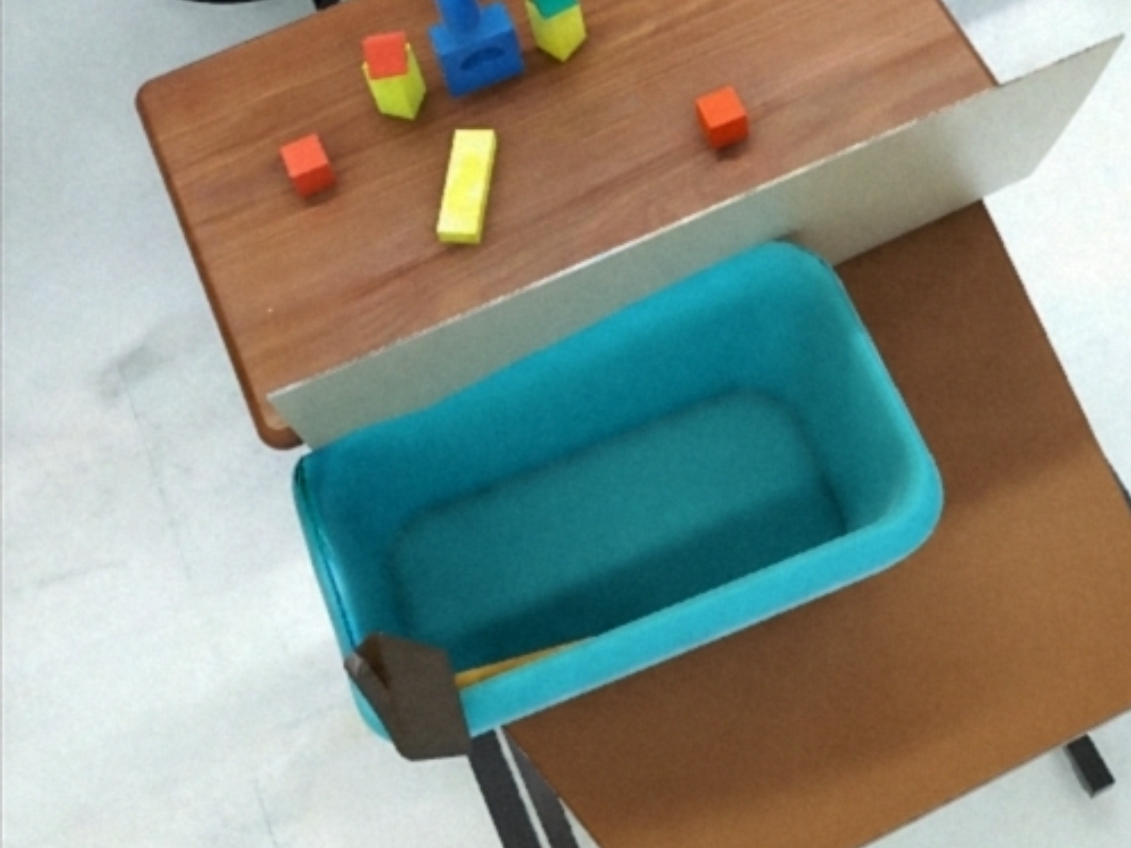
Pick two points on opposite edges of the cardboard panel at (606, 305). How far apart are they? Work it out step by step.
True size: about 59.8 cm
Opposite edges: (300, 436), (1082, 103)
Size in the image = sqrt((1082 - 300)^2 + (436 - 103)^2) = 850 px
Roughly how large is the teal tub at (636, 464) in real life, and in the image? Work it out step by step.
True size: about 40.7 cm
Opposite edges: (334, 632), (889, 374)
Size in the image = sqrt((889 - 334)^2 + (632 - 374)^2) = 612 px
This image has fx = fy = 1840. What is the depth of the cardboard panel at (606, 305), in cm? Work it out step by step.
Depth = focal length * true size / size in the image = 1840 * 59.8 / 850 = 129.4 cm
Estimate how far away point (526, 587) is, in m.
1.35
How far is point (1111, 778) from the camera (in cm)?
180.4
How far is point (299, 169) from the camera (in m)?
1.35
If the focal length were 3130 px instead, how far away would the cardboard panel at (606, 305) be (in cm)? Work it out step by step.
Depth = focal length * true size / size in the image = 3130 * 59.8 / 850 = 220.2 cm
